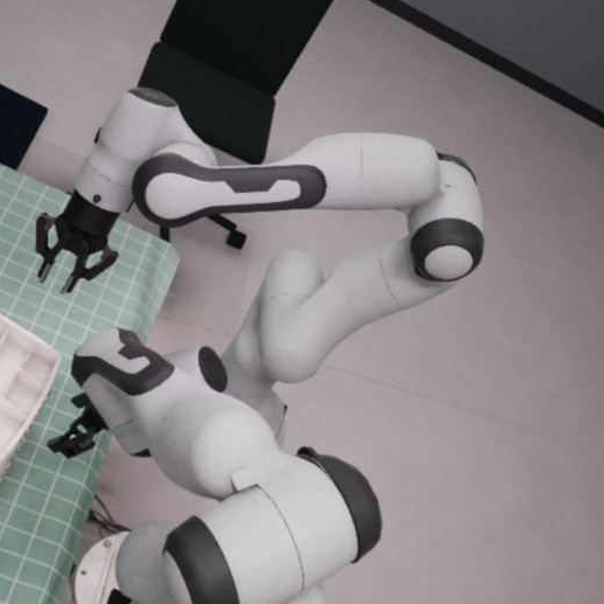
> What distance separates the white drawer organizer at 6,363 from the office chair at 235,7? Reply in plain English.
Somewhere around 5.5 feet.
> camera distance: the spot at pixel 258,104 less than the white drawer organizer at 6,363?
No.
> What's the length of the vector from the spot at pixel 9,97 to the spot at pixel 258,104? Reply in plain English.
I get 2.9 feet.
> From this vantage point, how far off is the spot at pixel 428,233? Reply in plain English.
Roughly 4.0 feet from the viewpoint.
